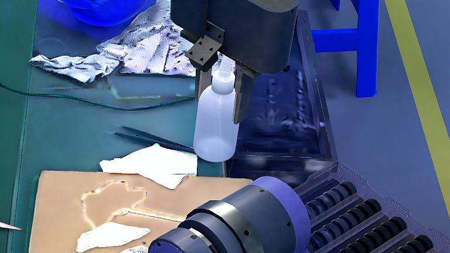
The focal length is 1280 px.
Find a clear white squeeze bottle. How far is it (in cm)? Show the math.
Location: (214, 106)
Edges: (196, 121), (238, 126)
Apparent span = sqrt((238 - 196)^2 + (126 - 121)^2) = 42 px
Real span: about 5.0 cm
Distance from the camera = focal length * real span / apparent span = 1280 * 5.0 / 42 = 152.4 cm
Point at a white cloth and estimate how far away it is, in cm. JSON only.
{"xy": [152, 161], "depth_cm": 161.6}
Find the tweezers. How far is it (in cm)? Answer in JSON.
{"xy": [148, 140], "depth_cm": 164.6}
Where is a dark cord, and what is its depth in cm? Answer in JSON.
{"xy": [32, 93], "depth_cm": 166.4}
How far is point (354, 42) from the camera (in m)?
3.10
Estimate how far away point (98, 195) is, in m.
1.56
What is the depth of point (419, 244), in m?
2.33
